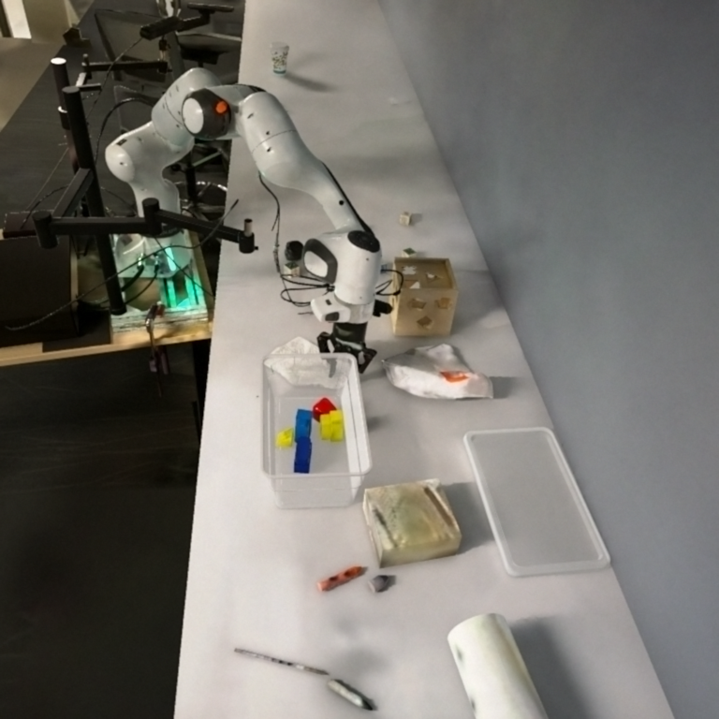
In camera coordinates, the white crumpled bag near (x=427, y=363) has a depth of 1.60 meters.
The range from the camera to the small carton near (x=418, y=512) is 1.22 meters.
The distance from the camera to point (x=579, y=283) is 1.35 meters.
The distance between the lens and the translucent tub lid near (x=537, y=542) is 1.25 meters.
